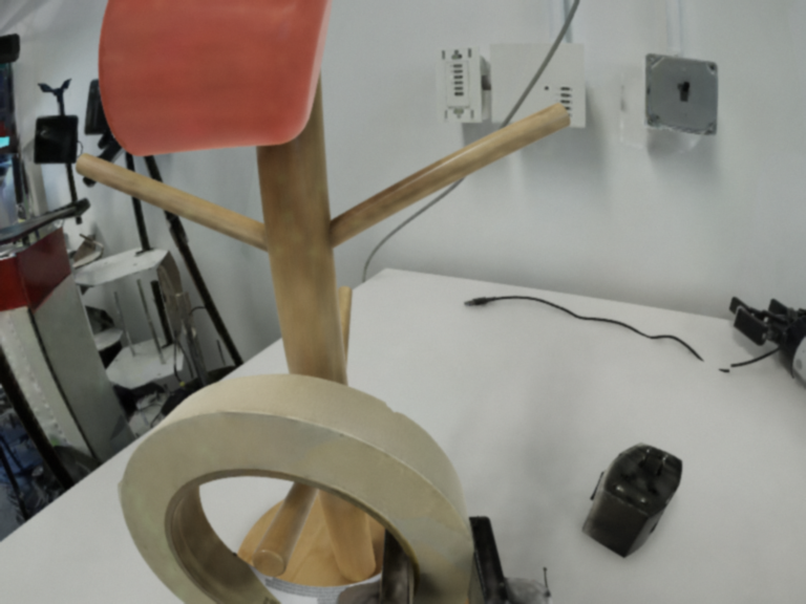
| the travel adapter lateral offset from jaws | Right by 5in. |
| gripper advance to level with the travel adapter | 3in. |
